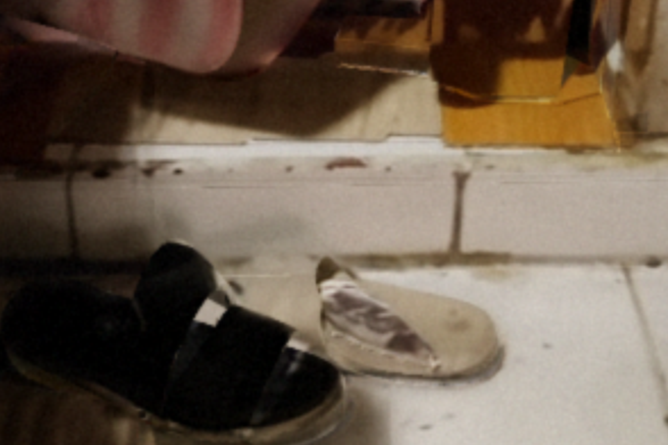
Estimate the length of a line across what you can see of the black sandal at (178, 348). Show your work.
Real size ≈ 12.2 cm
Endpoints: (150, 424), (210, 263)
Size in pixels = √((210 - 150)² + (424 - 263)²) = 172 px
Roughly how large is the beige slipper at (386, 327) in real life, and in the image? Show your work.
Real size ≈ 13.7 cm
Endpoints: (322, 306), (495, 364)
Size in pixels = √((495 - 322)² + (364 - 306)²) = 182 px
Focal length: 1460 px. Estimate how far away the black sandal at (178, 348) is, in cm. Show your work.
Depth = focal length · real size / size in pixels = 1460 · 12.2 / 172 = 103.6 cm
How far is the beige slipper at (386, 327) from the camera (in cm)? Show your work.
Depth = focal length · real size / size in pixels = 1460 · 13.7 / 182 = 109.9 cm
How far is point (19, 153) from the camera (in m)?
1.11
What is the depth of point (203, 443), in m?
1.00
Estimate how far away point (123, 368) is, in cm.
101.9
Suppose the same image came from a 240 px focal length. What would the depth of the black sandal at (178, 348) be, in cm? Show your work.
Depth = focal length · real size / size in pixels = 240 · 12.2 / 172 = 17.0 cm
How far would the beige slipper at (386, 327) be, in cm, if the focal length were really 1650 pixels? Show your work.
Depth = focal length · real size / size in pixels = 1650 · 13.7 / 182 = 124.2 cm
